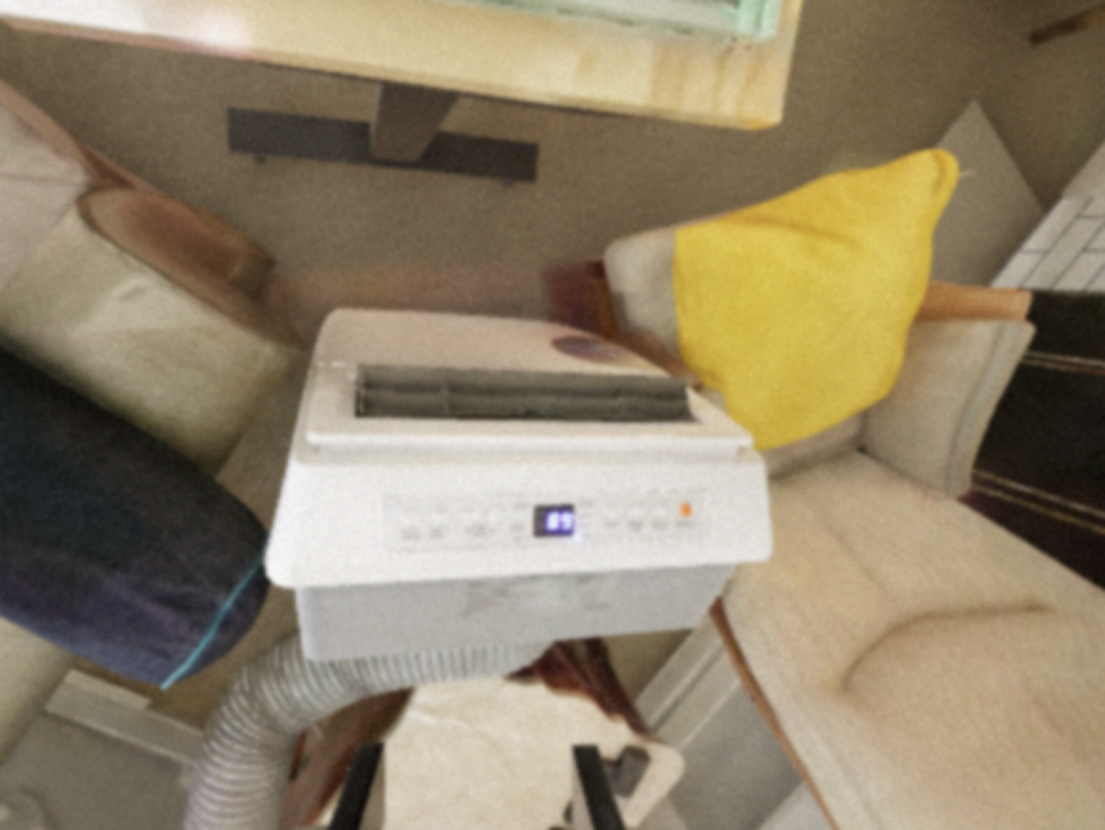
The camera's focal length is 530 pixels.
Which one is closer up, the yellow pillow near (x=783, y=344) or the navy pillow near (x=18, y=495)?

Between the yellow pillow near (x=783, y=344) and the navy pillow near (x=18, y=495), the lens is nearest to the navy pillow.

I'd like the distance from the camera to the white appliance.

The depth at the white appliance is 49.2 cm.

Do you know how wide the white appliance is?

The white appliance measures 45.7 cm across.

